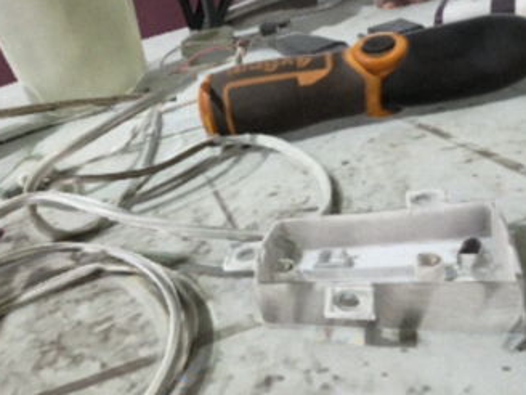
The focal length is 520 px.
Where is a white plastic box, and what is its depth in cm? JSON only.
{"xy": [398, 272], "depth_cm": 16.5}
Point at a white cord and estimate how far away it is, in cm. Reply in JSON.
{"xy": [36, 175], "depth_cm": 24.6}
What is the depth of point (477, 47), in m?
0.253
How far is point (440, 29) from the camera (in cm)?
26.3
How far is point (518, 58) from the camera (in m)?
0.251
